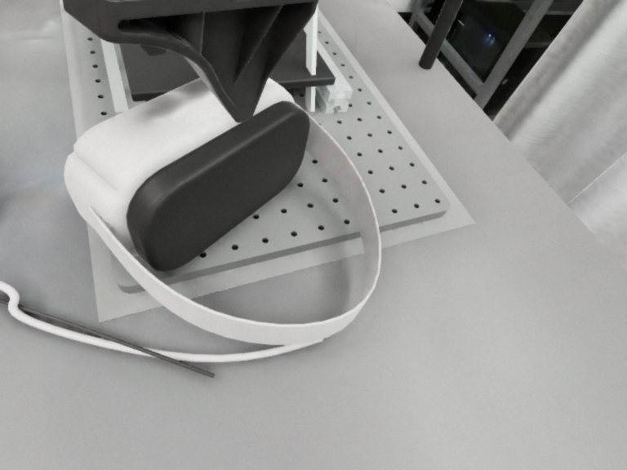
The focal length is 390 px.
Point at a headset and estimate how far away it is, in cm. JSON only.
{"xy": [175, 148], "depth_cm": 23.7}
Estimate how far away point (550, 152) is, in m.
1.773
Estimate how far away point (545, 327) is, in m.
0.336
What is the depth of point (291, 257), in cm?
32.8
